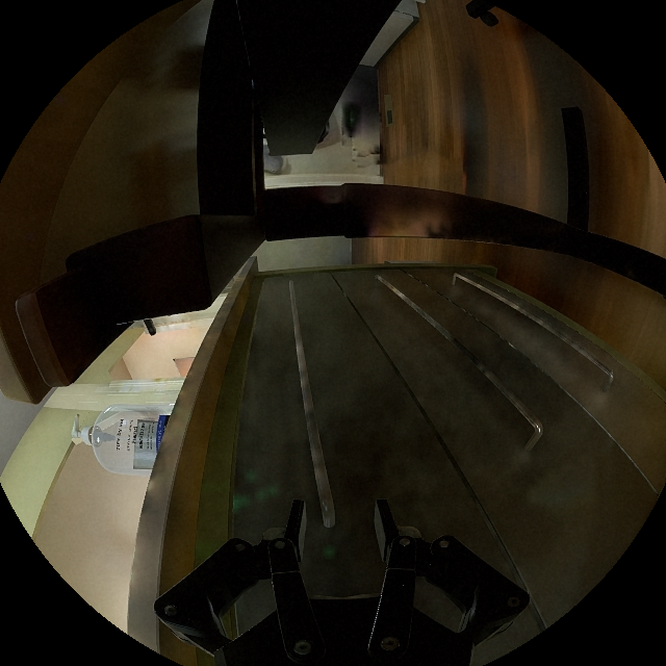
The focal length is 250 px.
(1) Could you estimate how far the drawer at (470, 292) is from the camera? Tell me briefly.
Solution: Roughly 22.4 inches.
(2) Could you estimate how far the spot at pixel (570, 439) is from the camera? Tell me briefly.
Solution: Roughly 6.7 inches.
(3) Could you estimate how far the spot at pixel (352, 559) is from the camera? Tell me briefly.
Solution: Roughly 4.7 inches.
